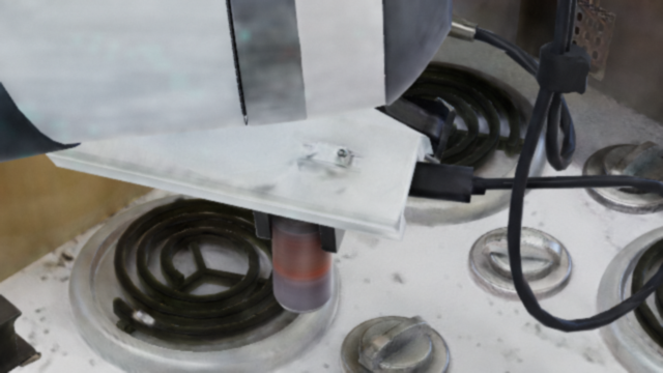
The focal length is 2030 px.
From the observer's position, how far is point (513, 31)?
118.3 cm

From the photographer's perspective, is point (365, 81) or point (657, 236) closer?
point (365, 81)

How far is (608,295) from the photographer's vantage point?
100.3cm

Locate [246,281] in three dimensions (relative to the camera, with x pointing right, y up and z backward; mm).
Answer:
(-42, -47, -997)

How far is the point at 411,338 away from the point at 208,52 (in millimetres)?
403

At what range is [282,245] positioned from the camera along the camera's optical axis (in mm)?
902

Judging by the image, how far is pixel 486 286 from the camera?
102.0 centimetres

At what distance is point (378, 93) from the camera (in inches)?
24.31

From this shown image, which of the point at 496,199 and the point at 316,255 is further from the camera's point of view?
the point at 496,199

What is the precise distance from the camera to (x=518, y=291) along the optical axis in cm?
71.2

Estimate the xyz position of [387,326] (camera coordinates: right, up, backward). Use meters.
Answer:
(0.027, -0.068, -0.984)

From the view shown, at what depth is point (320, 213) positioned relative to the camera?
2.323ft

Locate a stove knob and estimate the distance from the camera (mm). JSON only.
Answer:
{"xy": [377, 344], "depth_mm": 964}

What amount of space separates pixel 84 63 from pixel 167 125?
0.127 ft

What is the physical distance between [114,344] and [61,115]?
37.8 centimetres

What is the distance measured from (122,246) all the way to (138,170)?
0.986 ft

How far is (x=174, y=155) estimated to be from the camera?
718 millimetres

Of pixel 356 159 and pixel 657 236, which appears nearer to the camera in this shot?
pixel 356 159
